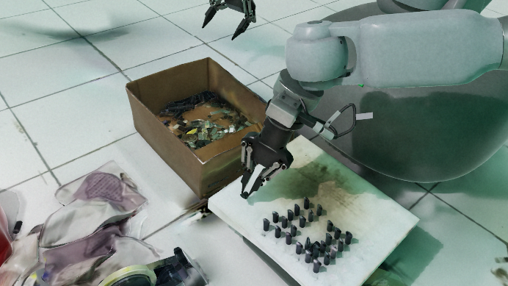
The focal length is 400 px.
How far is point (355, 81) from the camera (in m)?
0.586
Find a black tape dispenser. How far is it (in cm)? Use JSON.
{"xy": [183, 277], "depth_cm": 69.8}
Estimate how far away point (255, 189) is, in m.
0.713
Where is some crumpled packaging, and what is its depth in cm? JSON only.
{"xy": [100, 195], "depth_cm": 85.9}
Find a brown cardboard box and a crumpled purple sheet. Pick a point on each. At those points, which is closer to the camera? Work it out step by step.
Brown cardboard box: at (237, 95), depth ≈ 113.4 cm
Crumpled purple sheet: at (64, 265), depth ≈ 72.3 cm
Comparison: 72.3 < 113.4
Closer to the camera: crumpled purple sheet
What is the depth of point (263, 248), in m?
0.677
